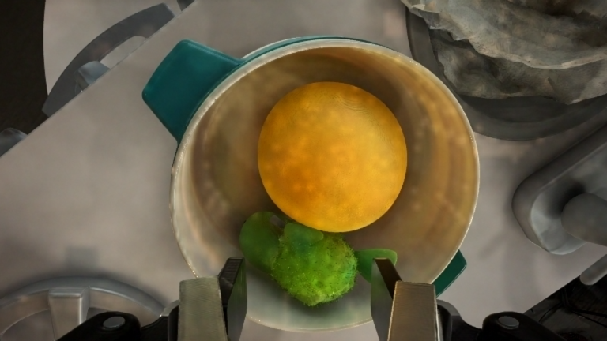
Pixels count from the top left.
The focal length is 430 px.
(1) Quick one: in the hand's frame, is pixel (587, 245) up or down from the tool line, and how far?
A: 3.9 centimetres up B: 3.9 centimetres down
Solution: B
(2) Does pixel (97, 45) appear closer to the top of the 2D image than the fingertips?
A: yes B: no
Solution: A
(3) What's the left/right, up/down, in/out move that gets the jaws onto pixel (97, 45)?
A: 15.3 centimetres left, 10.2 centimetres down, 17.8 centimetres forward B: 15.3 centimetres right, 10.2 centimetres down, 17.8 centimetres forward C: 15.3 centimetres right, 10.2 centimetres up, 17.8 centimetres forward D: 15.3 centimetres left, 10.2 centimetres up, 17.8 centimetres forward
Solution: D
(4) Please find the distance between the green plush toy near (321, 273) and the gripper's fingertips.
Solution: 2.1 centimetres
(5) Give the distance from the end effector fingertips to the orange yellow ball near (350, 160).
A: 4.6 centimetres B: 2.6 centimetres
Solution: A
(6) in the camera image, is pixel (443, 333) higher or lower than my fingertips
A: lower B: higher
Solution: A
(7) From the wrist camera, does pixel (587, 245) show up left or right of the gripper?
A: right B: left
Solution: A
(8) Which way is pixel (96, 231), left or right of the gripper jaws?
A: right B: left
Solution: B
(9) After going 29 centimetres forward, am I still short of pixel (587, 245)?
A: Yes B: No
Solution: B
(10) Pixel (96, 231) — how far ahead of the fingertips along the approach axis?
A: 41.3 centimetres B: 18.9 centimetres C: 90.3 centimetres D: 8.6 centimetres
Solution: D
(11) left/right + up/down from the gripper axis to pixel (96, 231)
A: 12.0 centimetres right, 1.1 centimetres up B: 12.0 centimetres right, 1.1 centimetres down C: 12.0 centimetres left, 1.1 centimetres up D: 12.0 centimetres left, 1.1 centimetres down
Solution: D
